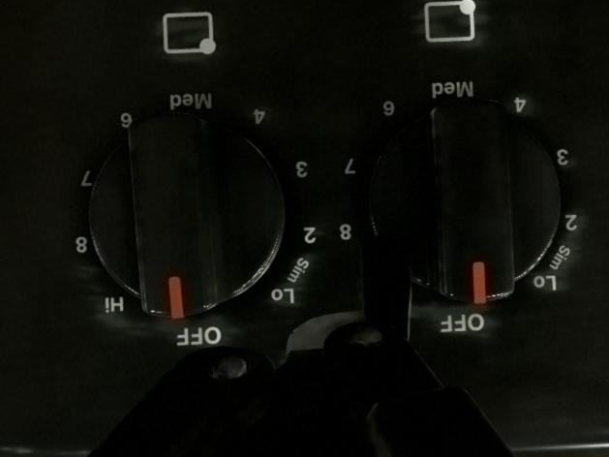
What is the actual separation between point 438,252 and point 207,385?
0.363ft

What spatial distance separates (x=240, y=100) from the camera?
249mm

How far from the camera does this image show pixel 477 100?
0.692ft

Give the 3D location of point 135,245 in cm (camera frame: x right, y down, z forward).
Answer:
(-4.3, 0.4, 23.6)

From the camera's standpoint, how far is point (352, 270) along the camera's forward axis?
0.248m

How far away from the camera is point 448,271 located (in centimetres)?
21.2

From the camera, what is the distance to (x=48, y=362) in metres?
0.253

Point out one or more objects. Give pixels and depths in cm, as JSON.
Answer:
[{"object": "stove knob", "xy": [151, 203], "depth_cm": 21.5}]

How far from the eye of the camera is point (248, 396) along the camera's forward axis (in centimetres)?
11.6

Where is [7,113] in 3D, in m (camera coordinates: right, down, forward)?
(-0.081, -0.032, 0.253)

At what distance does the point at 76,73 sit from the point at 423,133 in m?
0.098

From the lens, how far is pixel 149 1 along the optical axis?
250mm

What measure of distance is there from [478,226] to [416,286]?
41 millimetres

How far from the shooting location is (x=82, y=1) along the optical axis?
251 mm
